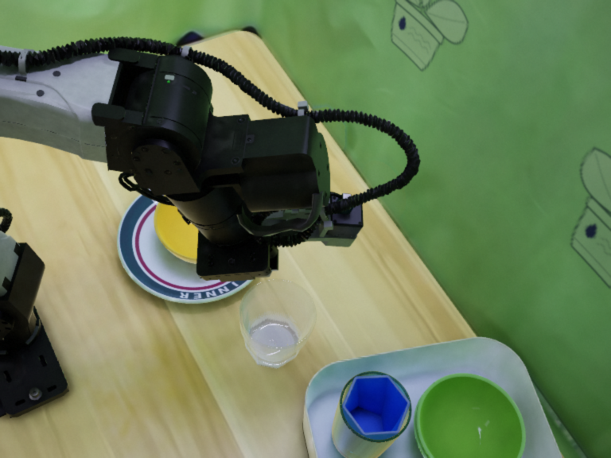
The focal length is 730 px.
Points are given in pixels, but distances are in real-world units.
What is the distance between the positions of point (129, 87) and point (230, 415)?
1.446 ft

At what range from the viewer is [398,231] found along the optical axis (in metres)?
0.986

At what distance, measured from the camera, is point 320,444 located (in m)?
0.815

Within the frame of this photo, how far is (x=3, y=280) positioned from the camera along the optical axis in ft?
2.301

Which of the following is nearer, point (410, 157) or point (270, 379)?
point (410, 157)

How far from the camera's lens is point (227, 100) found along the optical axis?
107.8 centimetres

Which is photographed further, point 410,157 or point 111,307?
point 111,307

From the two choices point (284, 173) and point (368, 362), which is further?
point (368, 362)

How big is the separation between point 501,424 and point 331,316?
235mm

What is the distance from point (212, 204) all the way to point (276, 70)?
0.611m

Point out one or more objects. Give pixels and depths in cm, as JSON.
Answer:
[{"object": "clear cup", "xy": [292, 322], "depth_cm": 87.1}]

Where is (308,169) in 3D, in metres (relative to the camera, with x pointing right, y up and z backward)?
(0.002, 0.043, -0.526)

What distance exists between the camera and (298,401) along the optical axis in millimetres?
843

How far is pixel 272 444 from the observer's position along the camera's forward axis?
0.813m

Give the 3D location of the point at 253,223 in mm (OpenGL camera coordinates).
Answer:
(-42, 4, -585)

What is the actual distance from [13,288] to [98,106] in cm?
31.4

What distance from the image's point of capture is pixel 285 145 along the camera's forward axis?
0.517 meters

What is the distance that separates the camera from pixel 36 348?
0.830m
